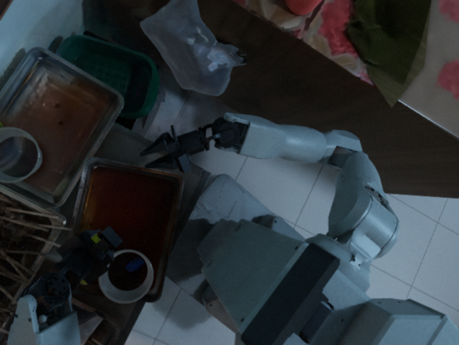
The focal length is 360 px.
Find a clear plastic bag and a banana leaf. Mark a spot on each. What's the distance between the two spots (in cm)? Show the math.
Clear plastic bag: pixel (211, 77), depth ≈ 120.5 cm
Banana leaf: pixel (398, 53), depth ≈ 99.9 cm
Gap in the image plane ≈ 52.5 cm
Depth gap = 120.5 - 99.9 = 20.6 cm
Distance = √(gap in the image plane² + depth gap²) = √(52.5² + 20.6²) = 56.4 cm
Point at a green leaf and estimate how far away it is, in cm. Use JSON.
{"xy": [389, 86], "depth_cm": 99.6}
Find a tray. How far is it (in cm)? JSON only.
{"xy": [57, 222], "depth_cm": 90.5}
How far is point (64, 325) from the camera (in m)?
0.66
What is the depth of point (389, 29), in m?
0.99
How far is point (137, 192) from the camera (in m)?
1.03
